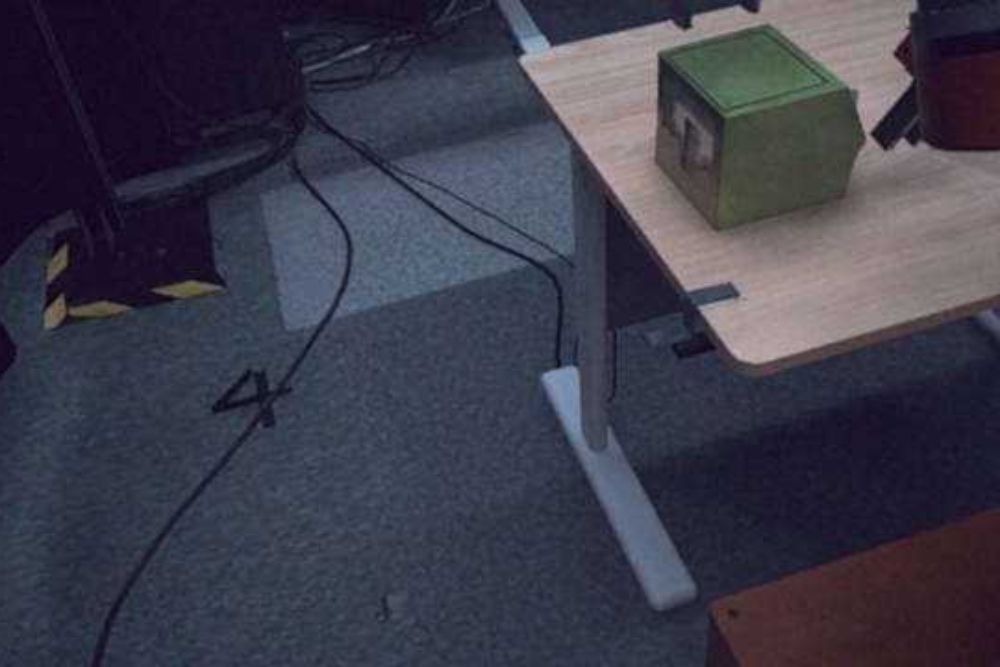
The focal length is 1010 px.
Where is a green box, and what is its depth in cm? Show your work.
Position in the image: (725, 91)
Opposite edges: (655, 150), (857, 98)
Size in the image = sqrt((857 - 655)^2 + (150 - 98)^2) = 209 px
Physical size ≈ 20.5 cm
Distance from the camera = focal length * physical size / size in the image = 1010 * 20.5 / 209 = 99.1 cm
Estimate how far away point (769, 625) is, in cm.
104.8
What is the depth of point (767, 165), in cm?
93.2
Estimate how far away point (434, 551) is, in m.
1.466
